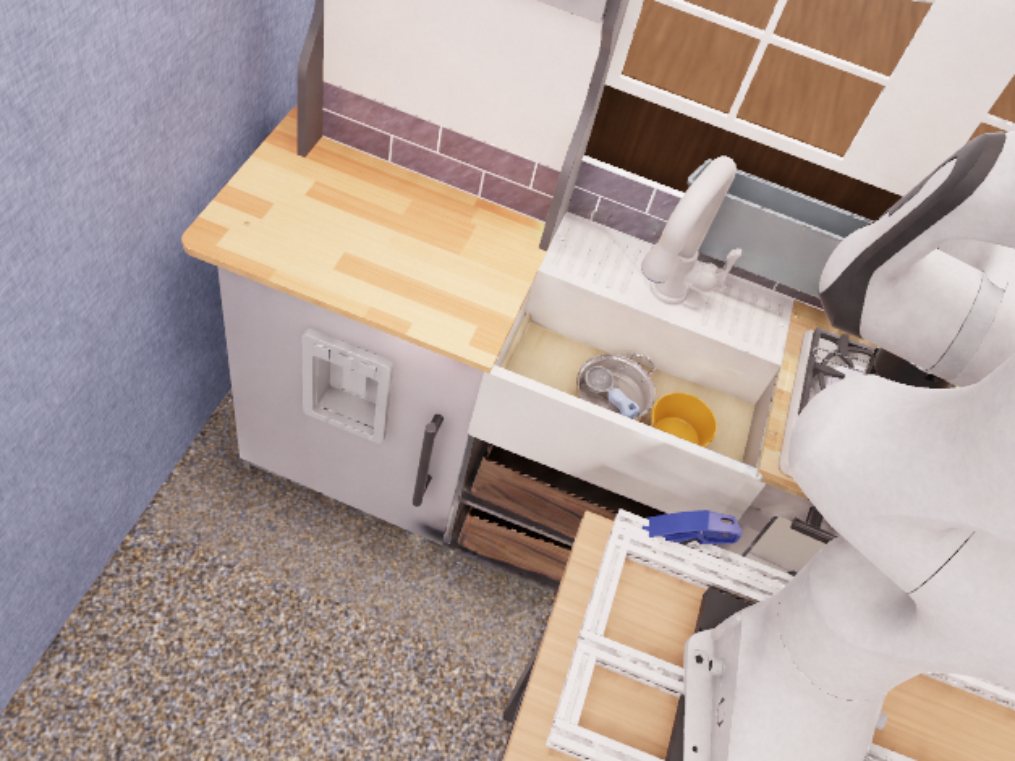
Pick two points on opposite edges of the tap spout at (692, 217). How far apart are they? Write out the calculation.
Physical span ≈ 15.3 cm
Opposite edges: (654, 281), (730, 158)
Apparent span = sqrt((730 - 654)^2 + (281 - 158)^2) = 145 px
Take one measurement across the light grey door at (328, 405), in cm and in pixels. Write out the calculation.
Physical span ≈ 33.7 cm
Opposite edges: (229, 366), (464, 459)
Apparent span = sqrt((464 - 229)^2 + (459 - 366)^2) = 253 px
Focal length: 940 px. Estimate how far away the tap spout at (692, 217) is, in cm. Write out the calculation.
Depth = focal length * physical span / apparent span = 940 * 15.3 / 145 = 99.2 cm
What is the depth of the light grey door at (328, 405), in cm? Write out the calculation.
Depth = focal length * physical span / apparent span = 940 * 33.7 / 253 = 125.2 cm
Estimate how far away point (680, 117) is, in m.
1.265
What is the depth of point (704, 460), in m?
1.064
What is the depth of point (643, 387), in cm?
119.4
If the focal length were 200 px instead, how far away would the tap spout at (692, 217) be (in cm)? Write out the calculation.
Depth = focal length * physical span / apparent span = 200 * 15.3 / 145 = 21.1 cm
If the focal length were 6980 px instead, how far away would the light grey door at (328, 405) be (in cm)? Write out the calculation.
Depth = focal length * physical span / apparent span = 6980 * 33.7 / 253 = 929.7 cm
